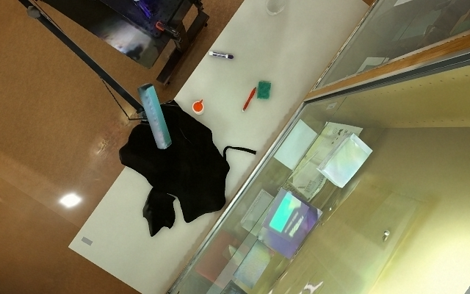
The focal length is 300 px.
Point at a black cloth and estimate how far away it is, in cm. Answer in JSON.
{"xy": [179, 162], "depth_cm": 140.9}
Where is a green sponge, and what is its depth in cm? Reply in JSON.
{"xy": [262, 90], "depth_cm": 146.3}
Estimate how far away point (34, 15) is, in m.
0.799
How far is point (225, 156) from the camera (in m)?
1.479
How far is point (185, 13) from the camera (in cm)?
135.7
